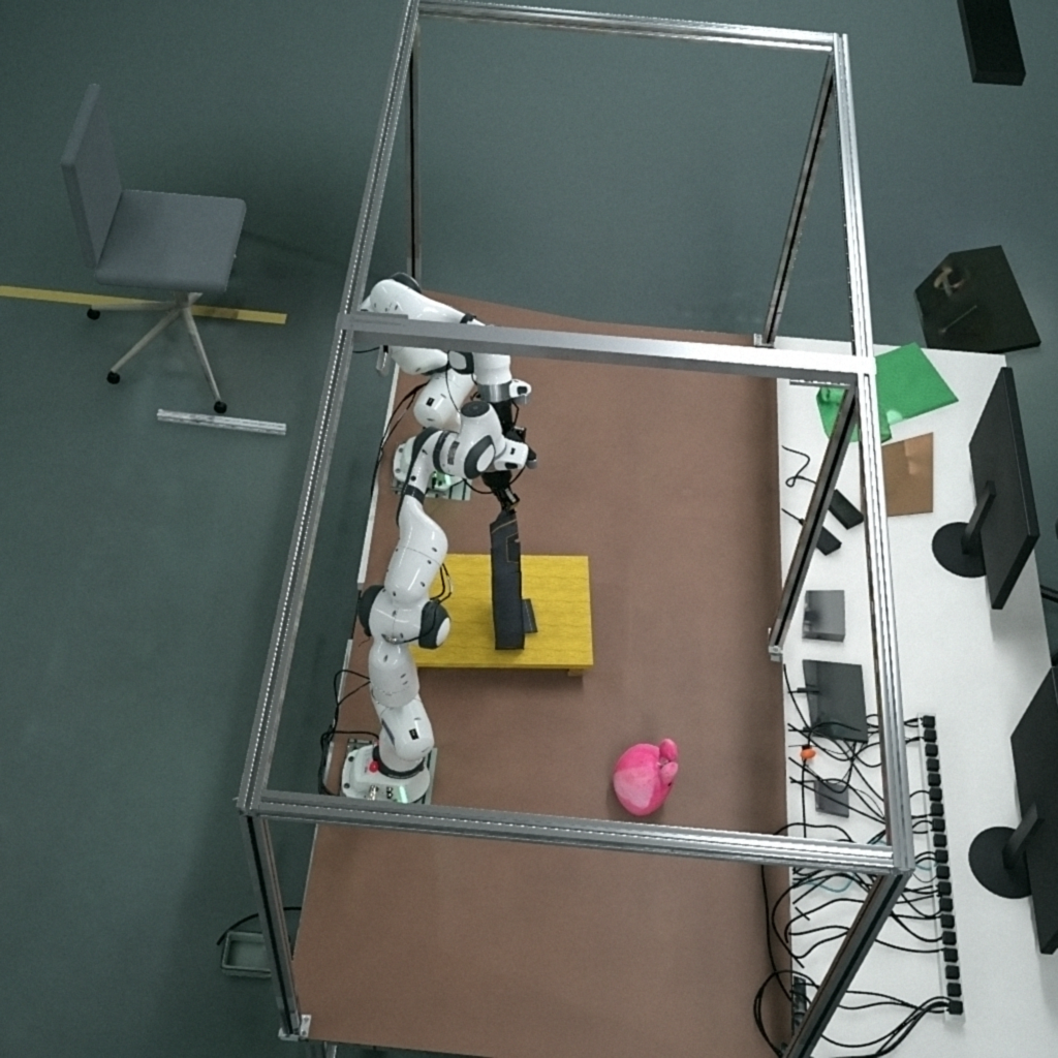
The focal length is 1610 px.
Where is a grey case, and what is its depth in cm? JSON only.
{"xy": [830, 627], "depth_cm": 452.7}
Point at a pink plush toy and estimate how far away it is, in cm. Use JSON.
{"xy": [646, 791], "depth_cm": 409.2}
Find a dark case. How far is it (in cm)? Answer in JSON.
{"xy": [839, 690], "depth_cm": 443.0}
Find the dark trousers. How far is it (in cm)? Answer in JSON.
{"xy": [508, 582], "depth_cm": 410.8}
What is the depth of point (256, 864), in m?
3.046
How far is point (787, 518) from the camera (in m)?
4.804
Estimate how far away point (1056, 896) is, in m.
3.796
